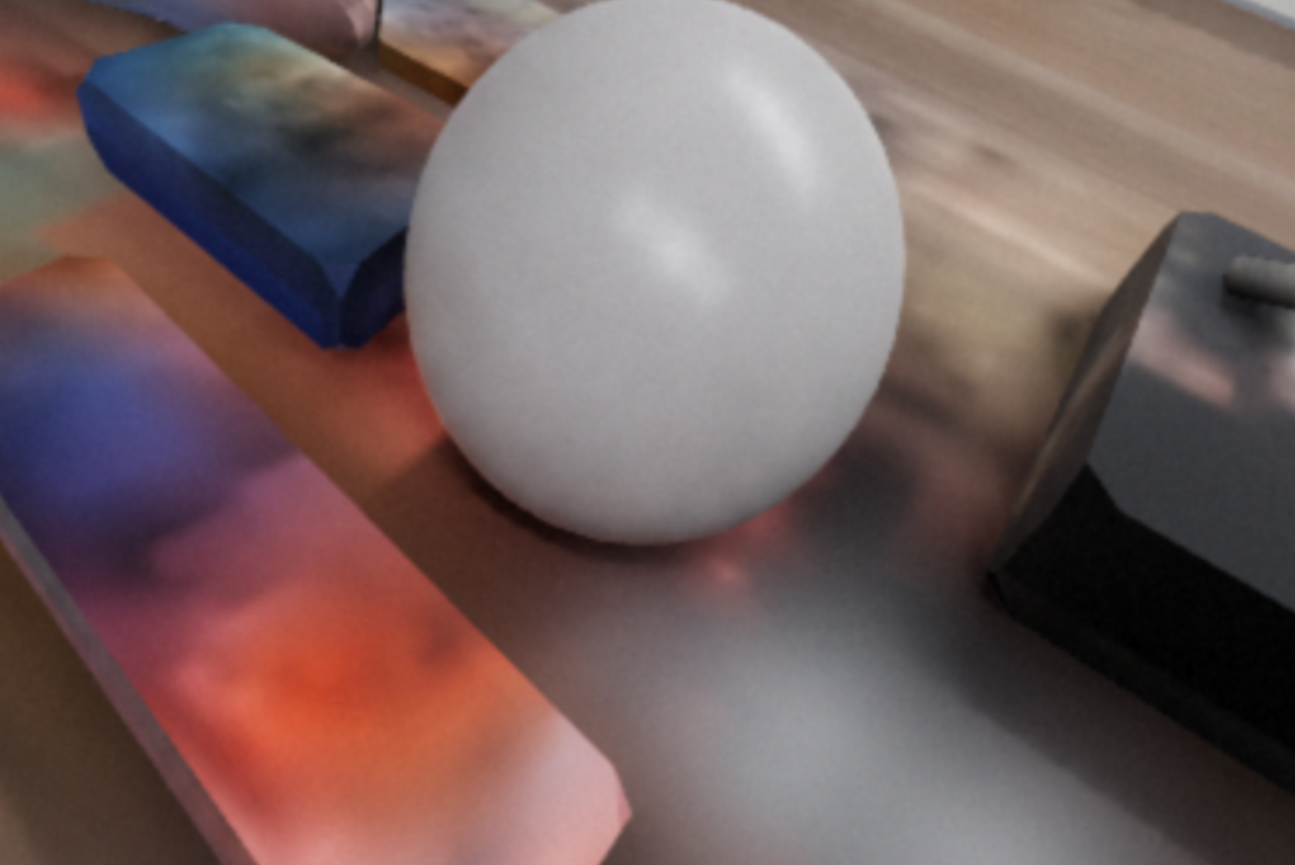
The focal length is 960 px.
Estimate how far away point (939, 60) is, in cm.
19.6
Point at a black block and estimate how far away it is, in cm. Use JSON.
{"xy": [1251, 533], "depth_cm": 8.6}
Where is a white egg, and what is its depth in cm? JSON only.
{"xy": [567, 203], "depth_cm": 7.3}
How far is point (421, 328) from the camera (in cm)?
8.3
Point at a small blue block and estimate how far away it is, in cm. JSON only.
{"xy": [244, 171], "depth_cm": 10.3}
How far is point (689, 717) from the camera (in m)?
0.084
